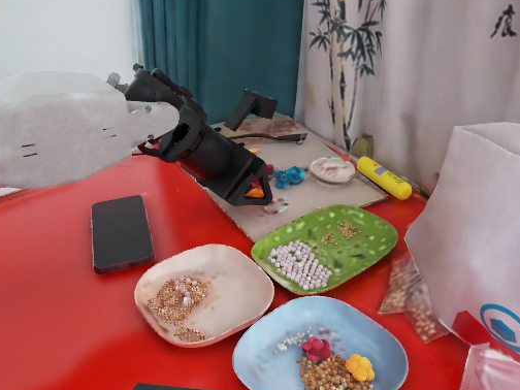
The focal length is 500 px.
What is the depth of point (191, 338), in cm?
49.7
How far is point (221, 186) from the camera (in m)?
0.59
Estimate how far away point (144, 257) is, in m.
0.60
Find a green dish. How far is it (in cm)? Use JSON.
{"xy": [376, 241], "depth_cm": 60.5}
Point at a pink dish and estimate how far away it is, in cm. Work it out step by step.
Location: (249, 282)
Opposite edges: (147, 322), (258, 267)
Size in pixels = √((258 - 147)² + (322 - 267)²) = 124 px
Physical size ≈ 13.5 cm
Distance = focal length × physical size / size in pixels = 500 × 13.5 / 124 = 54.4 cm
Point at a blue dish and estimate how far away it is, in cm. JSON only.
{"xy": [336, 324], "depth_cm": 49.4}
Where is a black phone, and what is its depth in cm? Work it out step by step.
Location: (123, 249)
Opposite edges: (92, 240), (149, 228)
Size in pixels = √((149 - 92)² + (240 - 228)²) = 58 px
Physical size ≈ 7.4 cm
Distance = focal length × physical size / size in pixels = 500 × 7.4 / 58 = 63.8 cm
